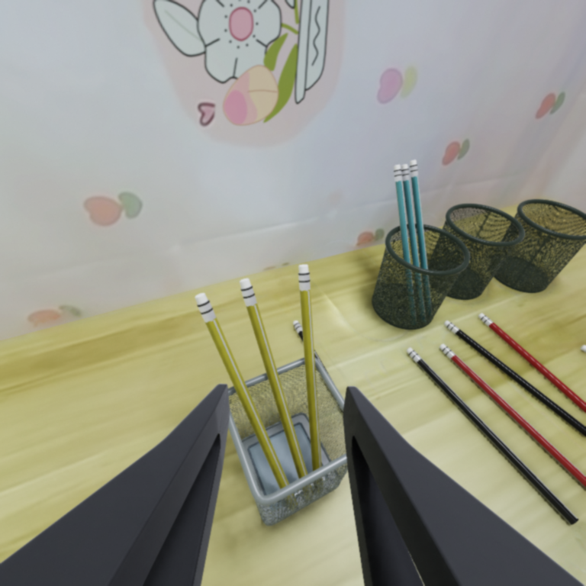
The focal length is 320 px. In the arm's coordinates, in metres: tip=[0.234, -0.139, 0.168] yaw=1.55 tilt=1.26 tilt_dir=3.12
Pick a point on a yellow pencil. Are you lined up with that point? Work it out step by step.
Yellow pencil: pixel (254, 313)
Where the gripper would land if it went straight down: (280, 516)
Offset right in the picture ≈ -0.022 m
Offset up in the picture ≈ 0.088 m
Picture right, in the arm's axes = (cos(yaw), sin(yaw)) = (cos(1.55), sin(1.55)) = (0.021, 1.000)
Picture up, in the arm's axes = (-sin(yaw), cos(yaw)) = (-1.000, 0.021)
Move = offset right × picture right + offset up × picture up = -0.022 × (0.021, 1.000) + 0.088 × (-1.000, 0.021) = (-0.088, -0.020) m
Target = tip + move = (0.234, -0.139) + (-0.088, -0.020) = (0.146, -0.159) m
Length of the move = √((-0.088)² + (-0.020)²) = 0.090 m
Lined up (within 0.02 m)? 0.090 ≥ 0.02, so no
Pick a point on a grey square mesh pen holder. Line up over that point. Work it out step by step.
Grey square mesh pen holder: pixel (248, 455)
Where the gripper would land if it went straight down: (280, 516)
Offset right in the picture ≈ -0.030 m
Offset up in the picture ≈ 0.043 m
Picture right, in the arm's axes = (cos(yaw), sin(yaw)) = (cos(1.55), sin(1.55)) = (0.021, 1.000)
Picture up, in the arm's axes = (-sin(yaw), cos(yaw)) = (-1.000, 0.021)
Move = offset right × picture right + offset up × picture up = -0.030 × (0.021, 1.000) + 0.043 × (-1.000, 0.021) = (-0.044, -0.029) m
Target = tip + move = (0.234, -0.139) + (-0.044, -0.029) = (0.190, -0.168) m
Length of the move = √((-0.044)² + (-0.029)²) = 0.053 m
Lined up to begin with (within 0.02 m)? 0.053 ≥ 0.02, so no
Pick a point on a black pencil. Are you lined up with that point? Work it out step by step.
Black pencil: pixel (497, 441)
Where the gripper would land if it went straight down: (280, 516)
Offset right in the picture ≈ 0.194 m
Offset up in the picture ≈ 0.058 m
Picture right, in the arm's axes = (cos(yaw), sin(yaw)) = (cos(1.55), sin(1.55)) = (0.021, 1.000)
Picture up, in the arm's axes = (-sin(yaw), cos(yaw)) = (-1.000, 0.021)
Move = offset right × picture right + offset up × picture up = 0.194 × (0.021, 1.000) + 0.058 × (-1.000, 0.021) = (-0.054, 0.195) m
Target = tip + move = (0.234, -0.139) + (-0.054, 0.195) = (0.180, 0.056) m
Length of the move = √((-0.054)² + 0.195²) = 0.202 m
Lined up (within 0.02 m)? 0.202 ≥ 0.02, so no
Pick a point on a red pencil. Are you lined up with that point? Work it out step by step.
Red pencil: pixel (538, 437)
Where the gripper would land if it went straight down: (280, 516)
Offset right in the picture ≈ 0.234 m
Offset up in the picture ≈ 0.062 m
Picture right, in the arm's axes = (cos(yaw), sin(yaw)) = (cos(1.55), sin(1.55)) = (0.021, 1.000)
Picture up, in the arm's axes = (-sin(yaw), cos(yaw)) = (-1.000, 0.021)
Move = offset right × picture right + offset up × picture up = 0.234 × (0.021, 1.000) + 0.062 × (-1.000, 0.021) = (-0.057, 0.235) m
Target = tip + move = (0.234, -0.139) + (-0.057, 0.235) = (0.177, 0.096) m
Length of the move = √((-0.057)² + 0.235²) = 0.242 m
Lined up (within 0.02 m)? 0.242 ≥ 0.02, so no
